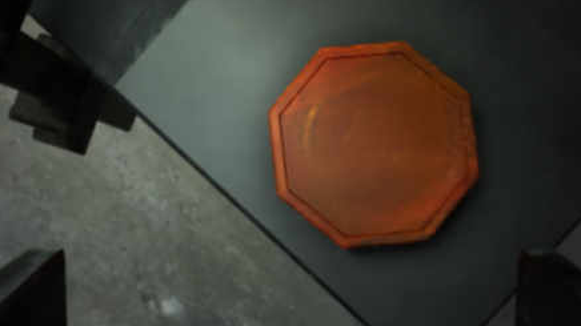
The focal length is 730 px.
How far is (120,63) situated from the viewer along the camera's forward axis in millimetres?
236

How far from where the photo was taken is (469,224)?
236mm

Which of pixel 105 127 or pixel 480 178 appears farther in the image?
pixel 105 127

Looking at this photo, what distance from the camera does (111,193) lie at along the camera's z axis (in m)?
1.085

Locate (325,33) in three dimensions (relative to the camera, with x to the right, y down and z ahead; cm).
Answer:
(1.1, -4.2, 23.7)

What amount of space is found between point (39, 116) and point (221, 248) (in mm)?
827

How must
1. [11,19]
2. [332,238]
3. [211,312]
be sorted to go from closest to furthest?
[11,19], [332,238], [211,312]

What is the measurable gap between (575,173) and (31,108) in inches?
7.60

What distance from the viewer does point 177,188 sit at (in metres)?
1.086

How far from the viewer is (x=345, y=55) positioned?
0.229m

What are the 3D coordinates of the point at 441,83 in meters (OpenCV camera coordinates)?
(0.047, -0.025, 0.229)

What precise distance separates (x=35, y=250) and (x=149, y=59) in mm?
112

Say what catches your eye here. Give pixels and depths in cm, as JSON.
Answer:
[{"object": "octagonal orange coaster", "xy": [343, 161], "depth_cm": 22.9}]

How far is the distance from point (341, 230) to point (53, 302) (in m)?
0.113

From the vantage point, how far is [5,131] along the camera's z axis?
1.085 metres

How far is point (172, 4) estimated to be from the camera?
23.6 cm

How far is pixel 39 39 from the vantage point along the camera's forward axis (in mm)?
273

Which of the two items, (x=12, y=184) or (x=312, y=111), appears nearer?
(x=312, y=111)
